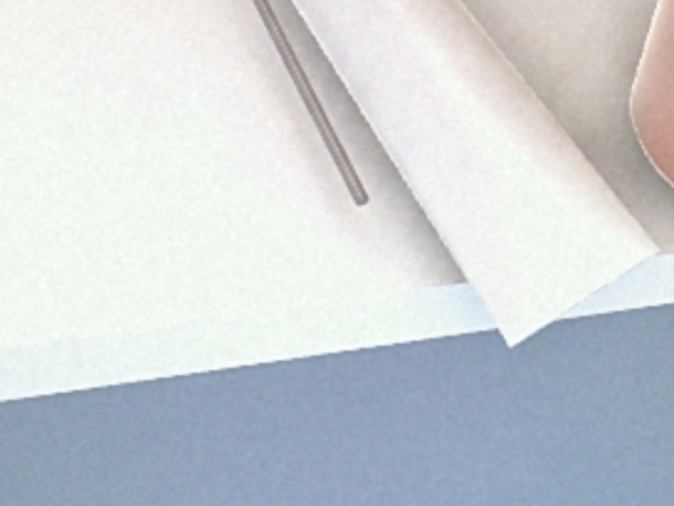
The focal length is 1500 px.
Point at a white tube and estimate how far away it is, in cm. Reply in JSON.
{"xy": [544, 201], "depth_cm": 26.7}
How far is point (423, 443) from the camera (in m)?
0.332
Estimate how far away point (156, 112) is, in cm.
30.0
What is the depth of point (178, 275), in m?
0.276
